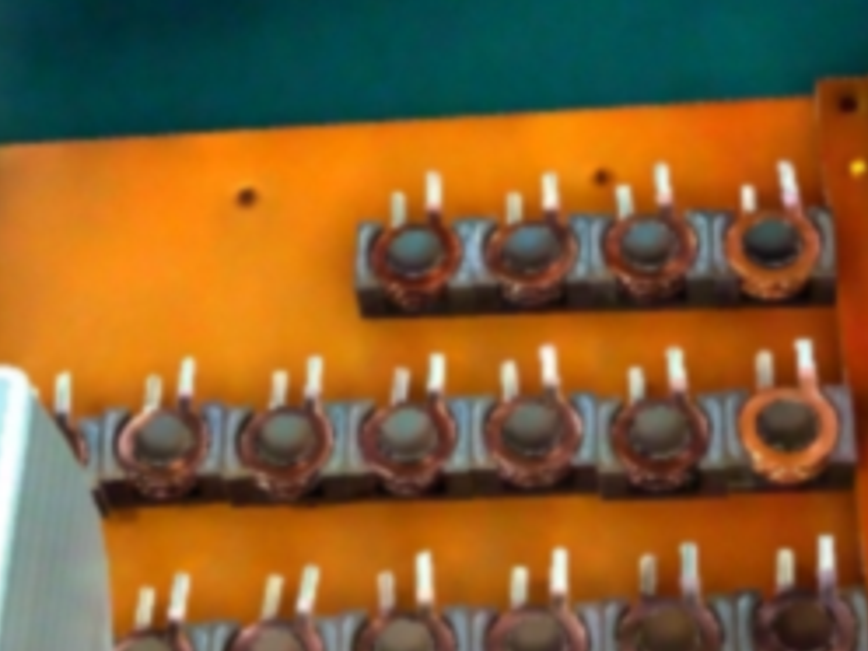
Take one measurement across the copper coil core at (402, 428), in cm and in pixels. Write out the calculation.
True size ≈ 3.2 cm
Edges: (347, 431), (468, 426)
Size in pixels = √((468 − 347)² + (431 − 426)²) = 121 px
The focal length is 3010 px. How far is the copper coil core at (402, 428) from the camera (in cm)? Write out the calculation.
Distance from the camera = focal length × true size ÷ size in pixels = 3010 × 3.2 ÷ 121 = 79.6 cm
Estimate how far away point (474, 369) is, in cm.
81.4
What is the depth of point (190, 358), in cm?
81.3
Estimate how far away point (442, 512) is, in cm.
78.7
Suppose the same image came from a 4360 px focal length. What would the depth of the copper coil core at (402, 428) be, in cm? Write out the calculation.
Distance from the camera = focal length × true size ÷ size in pixels = 4360 × 3.2 ÷ 121 = 115.3 cm
